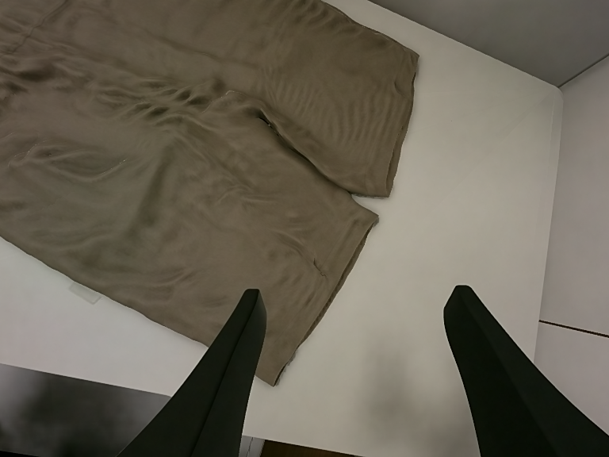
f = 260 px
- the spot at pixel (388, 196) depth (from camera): 13in
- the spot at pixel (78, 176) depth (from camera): 12in
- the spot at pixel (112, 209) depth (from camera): 12in
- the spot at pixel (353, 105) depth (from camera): 14in
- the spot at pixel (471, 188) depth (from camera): 14in
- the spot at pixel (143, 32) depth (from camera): 14in
